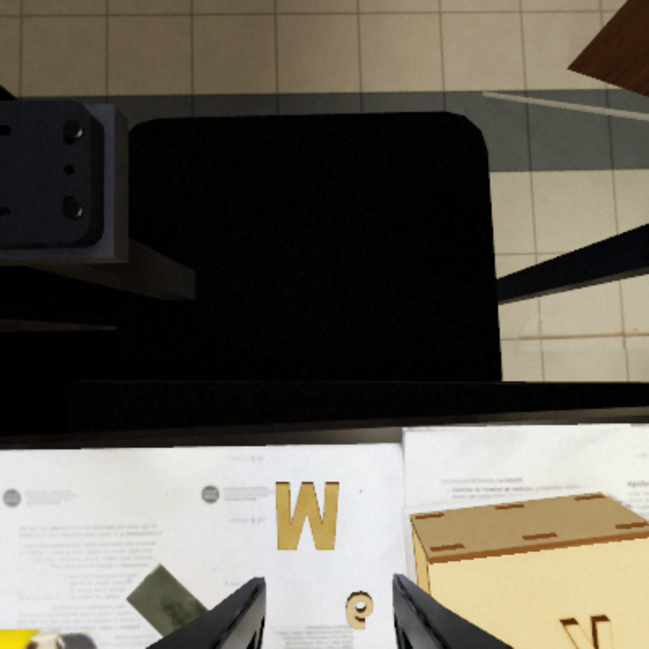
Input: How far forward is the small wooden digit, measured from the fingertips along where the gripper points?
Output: 45 mm
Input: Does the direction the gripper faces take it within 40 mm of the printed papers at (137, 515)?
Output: nope
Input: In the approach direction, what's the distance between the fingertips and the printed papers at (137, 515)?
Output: 42 mm
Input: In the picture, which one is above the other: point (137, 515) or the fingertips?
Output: point (137, 515)
